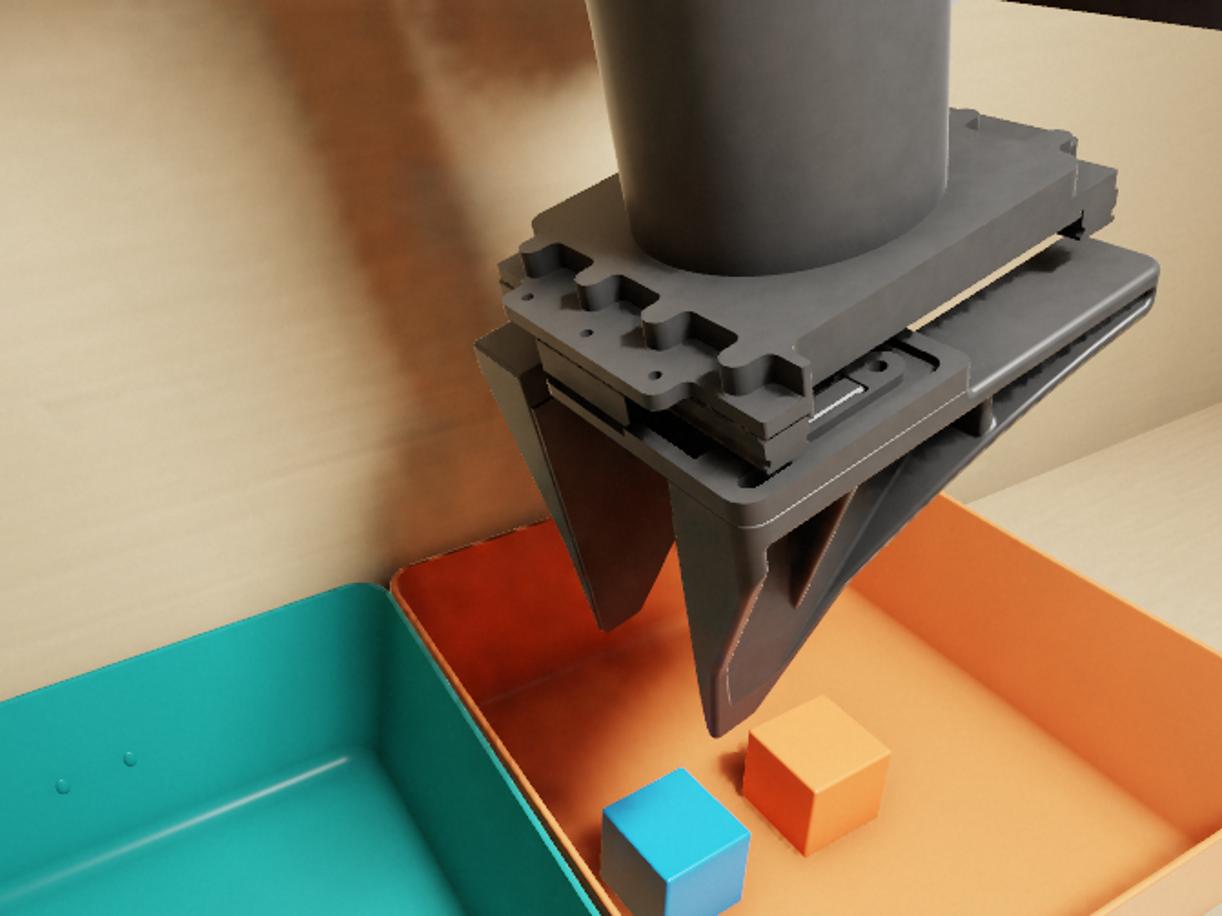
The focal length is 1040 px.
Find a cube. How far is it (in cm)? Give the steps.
Location: (809, 785)
Edge pixels: (764, 722), (865, 822)
Apparent span = √((865 - 764)² + (822 - 722)²) = 142 px
True span ≈ 4.4 cm
Depth = focal length × true span / apparent span = 1040 × 4.4 / 142 = 32.2 cm
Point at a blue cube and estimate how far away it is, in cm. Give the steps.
Location: (658, 827)
Edge pixels: (613, 891), (733, 816)
Apparent span = √((733 - 613)² + (891 - 816)²) = 142 px
True span ≈ 4.2 cm
Depth = focal length × true span / apparent span = 1040 × 4.2 / 142 = 30.8 cm
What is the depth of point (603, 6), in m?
0.159
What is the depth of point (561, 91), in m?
0.281
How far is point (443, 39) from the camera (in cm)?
25.9
